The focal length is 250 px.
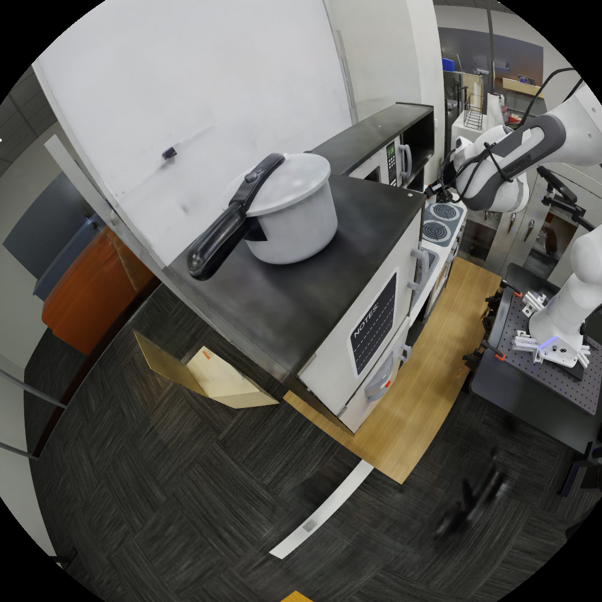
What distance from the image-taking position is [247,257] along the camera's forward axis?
314mm

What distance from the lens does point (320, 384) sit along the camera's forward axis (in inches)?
11.25

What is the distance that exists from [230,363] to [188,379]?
0.462 metres

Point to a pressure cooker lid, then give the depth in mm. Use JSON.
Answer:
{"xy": [250, 199], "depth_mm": 215}

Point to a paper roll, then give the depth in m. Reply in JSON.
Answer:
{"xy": [494, 104], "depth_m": 0.585}

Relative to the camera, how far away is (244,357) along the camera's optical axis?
1.585 m

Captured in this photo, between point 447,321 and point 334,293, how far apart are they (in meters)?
1.085

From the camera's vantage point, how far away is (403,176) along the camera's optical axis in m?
0.557

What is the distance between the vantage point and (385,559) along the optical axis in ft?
2.230

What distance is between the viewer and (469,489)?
2.534 feet

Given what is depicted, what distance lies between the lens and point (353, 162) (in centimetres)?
39.8

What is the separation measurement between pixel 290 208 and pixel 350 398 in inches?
14.95

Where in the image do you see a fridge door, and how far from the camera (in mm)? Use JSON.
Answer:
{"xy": [372, 397], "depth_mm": 628}

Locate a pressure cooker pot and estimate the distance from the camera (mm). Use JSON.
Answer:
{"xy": [286, 236], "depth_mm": 243}

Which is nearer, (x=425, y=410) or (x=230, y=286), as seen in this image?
(x=230, y=286)

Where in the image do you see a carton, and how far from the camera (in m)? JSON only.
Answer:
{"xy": [228, 381], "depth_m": 1.188}

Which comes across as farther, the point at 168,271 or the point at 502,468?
the point at 502,468

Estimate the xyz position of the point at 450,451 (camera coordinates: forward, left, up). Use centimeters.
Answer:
(93.0, -75.4, -76.0)

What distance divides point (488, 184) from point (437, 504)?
133.8cm

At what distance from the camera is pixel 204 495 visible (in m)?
1.087

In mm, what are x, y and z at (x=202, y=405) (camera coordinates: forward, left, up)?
(1453, 653, -692)
